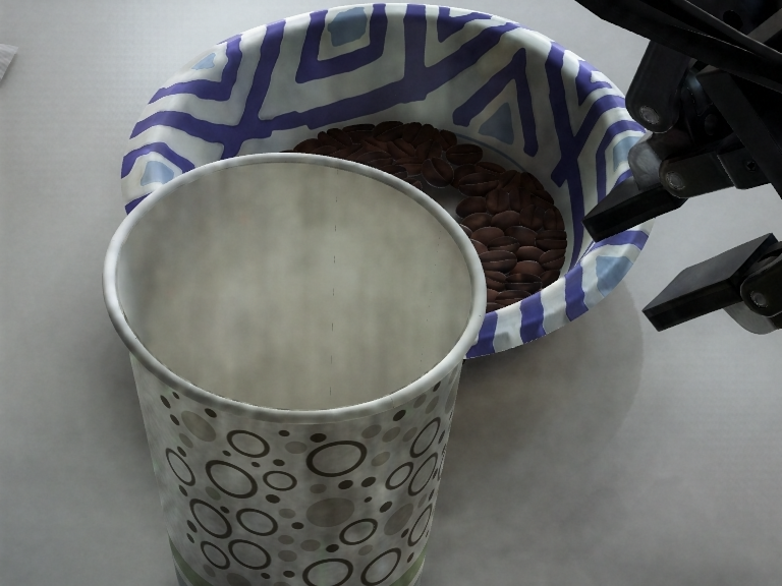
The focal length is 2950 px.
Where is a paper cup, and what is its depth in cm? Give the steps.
Location: (274, 390)
Opposite edges: (132, 369), (461, 369)
Size in pixels = 461 − 132 = 329 px
Real size ≈ 7.7 cm
Depth = focal length × real size ÷ size in pixels = 2950 × 7.7 ÷ 329 = 69.0 cm
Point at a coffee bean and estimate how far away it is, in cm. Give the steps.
Location: (513, 191)
Opposite edges: (459, 190), (541, 185)
Size in pixels = √((541 − 459)² + (190 − 185)²) = 82 px
Real size ≈ 2.4 cm
Depth = focal length × real size ÷ size in pixels = 2950 × 2.4 ÷ 82 = 86.3 cm
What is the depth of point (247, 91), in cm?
87.1
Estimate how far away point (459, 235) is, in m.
0.697
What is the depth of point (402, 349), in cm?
73.5
